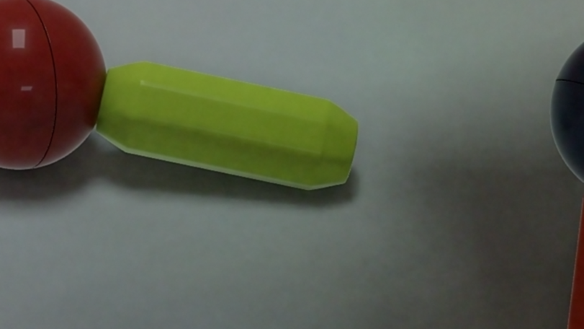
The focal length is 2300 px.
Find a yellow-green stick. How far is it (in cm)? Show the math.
Location: (183, 104)
Edges: (101, 99), (354, 152)
Apparent span = sqrt((354 - 101)^2 + (152 - 99)^2) = 258 px
Physical span ≈ 5.1 cm
Depth = focal length * physical span / apparent span = 2300 * 5.1 / 258 = 45.5 cm
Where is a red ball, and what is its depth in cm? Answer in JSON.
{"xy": [9, 66], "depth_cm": 44.1}
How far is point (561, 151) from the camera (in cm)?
43.9
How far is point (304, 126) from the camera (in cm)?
45.2
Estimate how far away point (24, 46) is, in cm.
44.2
